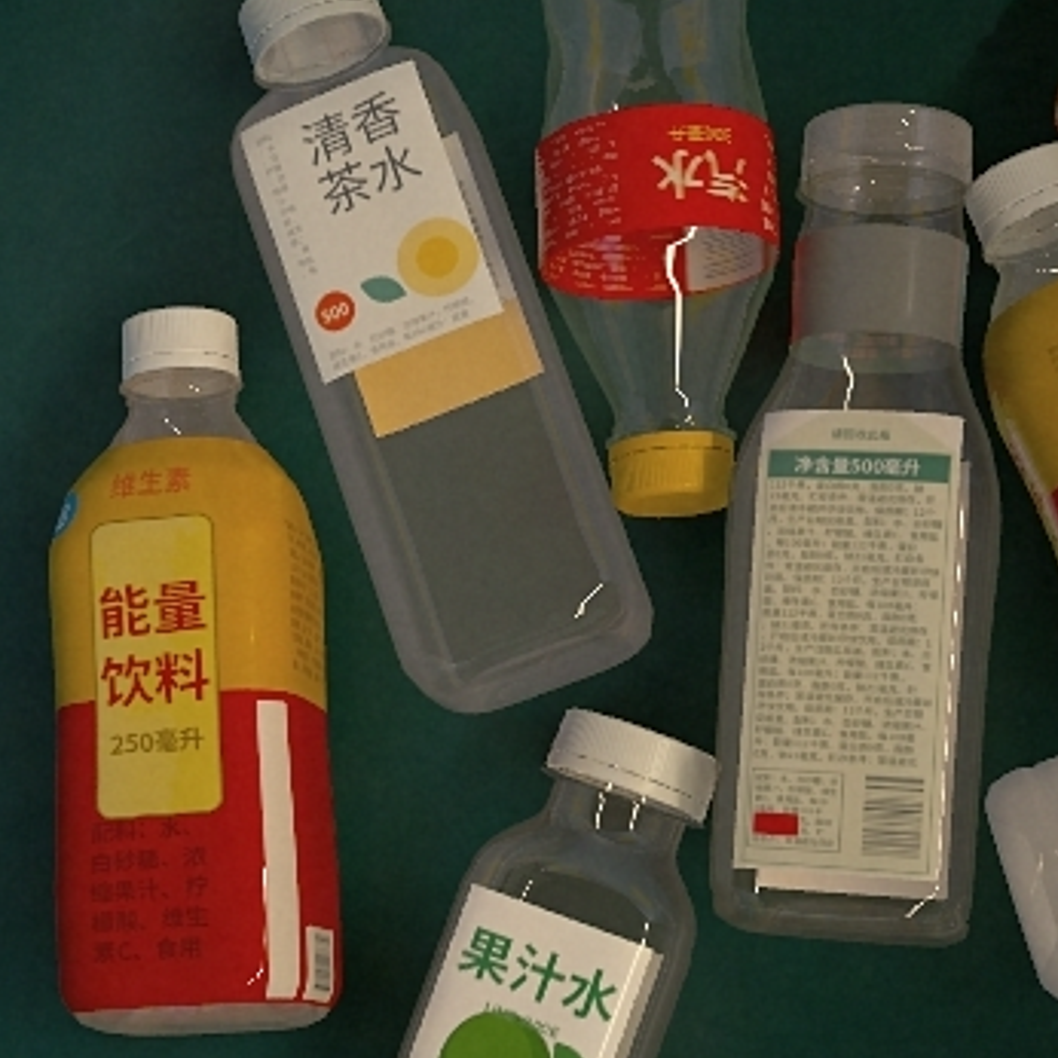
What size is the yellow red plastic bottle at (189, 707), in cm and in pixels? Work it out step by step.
Physical size ~ 16.9 cm
Edge pixels: (178, 367), (201, 1033)
Size in pixels = sqrt((201 - 178)**2 + (1033 - 367)**2) = 666 px
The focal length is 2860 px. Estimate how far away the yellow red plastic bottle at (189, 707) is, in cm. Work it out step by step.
Depth = focal length * physical size / size in pixels = 2860 * 16.9 / 666 = 72.6 cm
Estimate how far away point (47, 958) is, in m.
0.762
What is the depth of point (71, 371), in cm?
78.7
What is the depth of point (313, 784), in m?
0.709
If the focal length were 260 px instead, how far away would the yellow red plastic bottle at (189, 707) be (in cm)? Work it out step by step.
Depth = focal length * physical size / size in pixels = 260 * 16.9 / 666 = 6.6 cm
